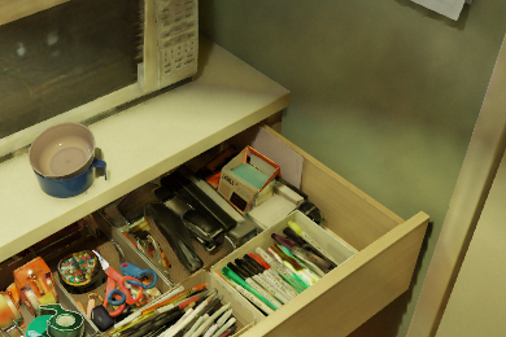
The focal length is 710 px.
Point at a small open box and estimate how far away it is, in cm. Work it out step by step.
Position in the image: (245, 185)
Edge pixels: (229, 201), (268, 159)
Size in the image = √((268 − 229)² + (201 − 159)²) = 57 px
Actual size ≈ 11.6 cm
Distance from the camera = focal length × actual size / size in the image = 710 × 11.6 / 57 = 144.5 cm
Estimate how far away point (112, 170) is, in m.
1.26
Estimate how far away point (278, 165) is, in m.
1.44
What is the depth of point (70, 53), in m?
1.21
